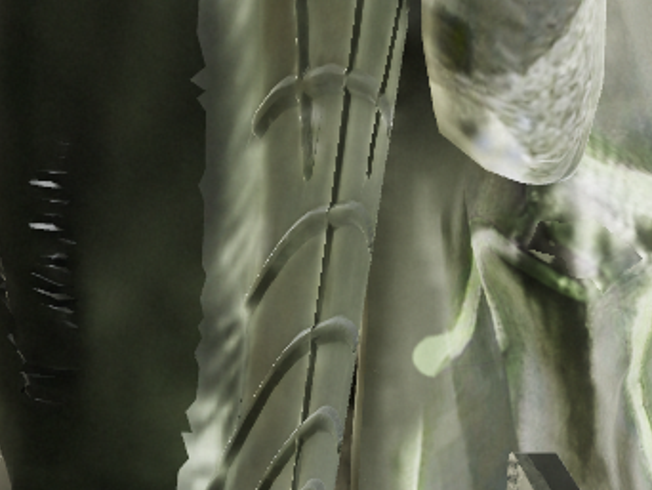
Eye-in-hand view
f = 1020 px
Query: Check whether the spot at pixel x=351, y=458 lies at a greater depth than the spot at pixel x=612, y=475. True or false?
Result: False.
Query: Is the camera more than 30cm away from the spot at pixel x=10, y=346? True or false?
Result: False.
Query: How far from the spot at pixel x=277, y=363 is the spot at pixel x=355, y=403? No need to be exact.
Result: Around 10cm.
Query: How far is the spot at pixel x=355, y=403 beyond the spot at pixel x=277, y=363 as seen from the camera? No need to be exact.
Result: Around 10cm.
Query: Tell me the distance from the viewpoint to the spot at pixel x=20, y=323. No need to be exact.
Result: Around 13cm.
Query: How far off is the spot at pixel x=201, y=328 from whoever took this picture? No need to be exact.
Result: Around 13cm.
